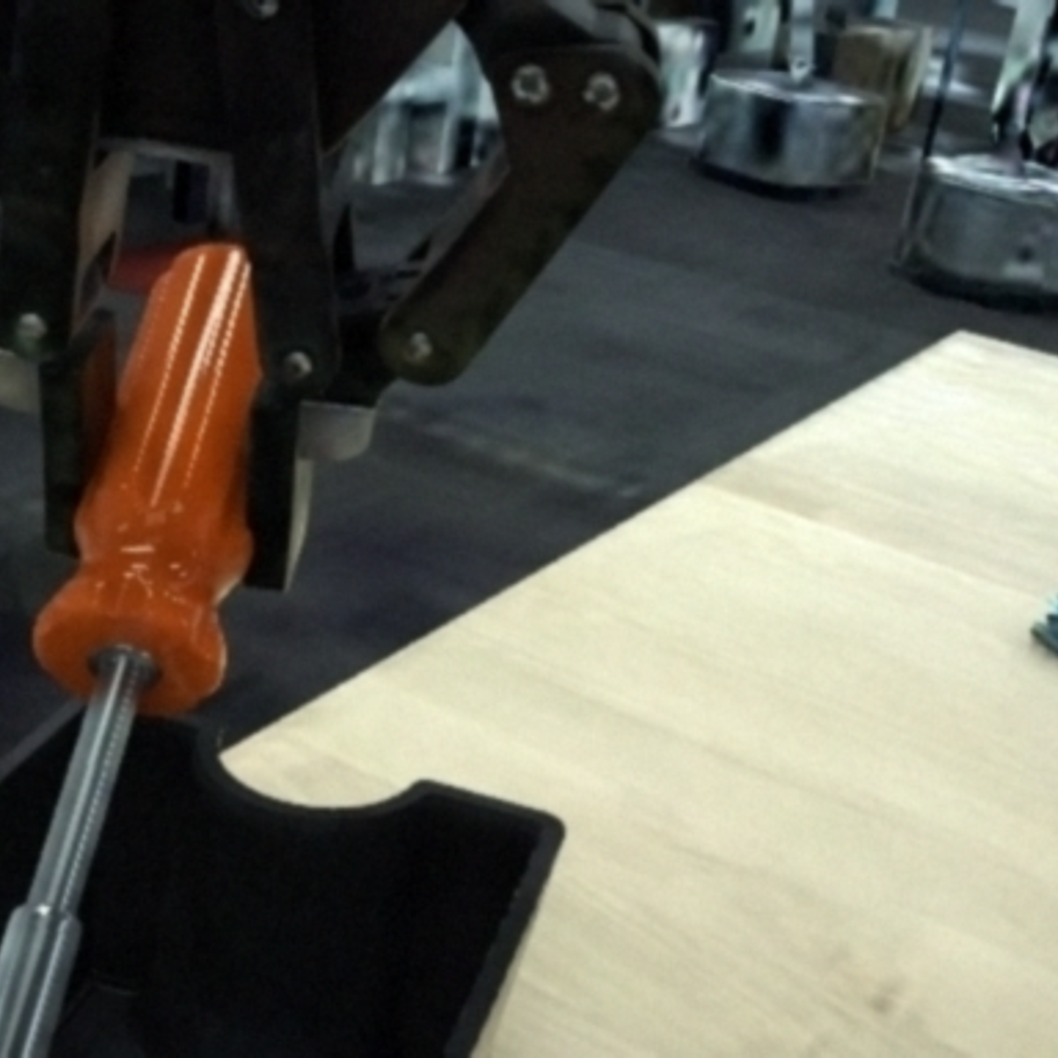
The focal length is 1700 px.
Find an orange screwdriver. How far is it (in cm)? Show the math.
Pixel: (188, 486)
Edges: (35, 628), (214, 690)
Apparent size = sqrt((214 - 35)^2 + (690 - 628)^2) = 189 px
Physical size ≈ 2.9 cm
Depth = focal length * physical size / apparent size = 1700 * 2.9 / 189 = 26.1 cm
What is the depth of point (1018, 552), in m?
0.61
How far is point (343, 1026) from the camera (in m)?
0.30
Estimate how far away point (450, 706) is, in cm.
45.2
